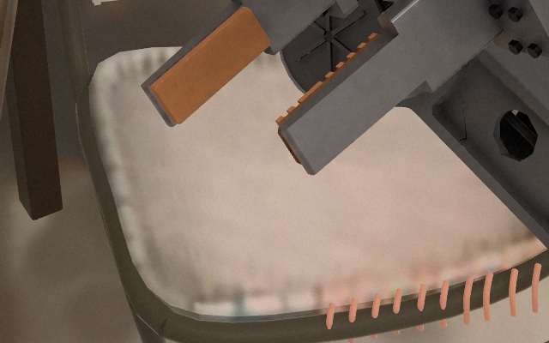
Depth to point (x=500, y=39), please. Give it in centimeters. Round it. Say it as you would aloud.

forty-six centimetres

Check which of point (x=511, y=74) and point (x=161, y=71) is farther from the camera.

point (x=511, y=74)

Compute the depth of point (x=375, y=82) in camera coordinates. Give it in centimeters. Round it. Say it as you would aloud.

forty-four centimetres

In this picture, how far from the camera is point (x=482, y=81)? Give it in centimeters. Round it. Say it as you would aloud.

seventy-seven centimetres

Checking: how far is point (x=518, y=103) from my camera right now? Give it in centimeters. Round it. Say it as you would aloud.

seventy-six centimetres

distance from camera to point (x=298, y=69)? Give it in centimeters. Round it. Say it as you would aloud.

seventy-seven centimetres

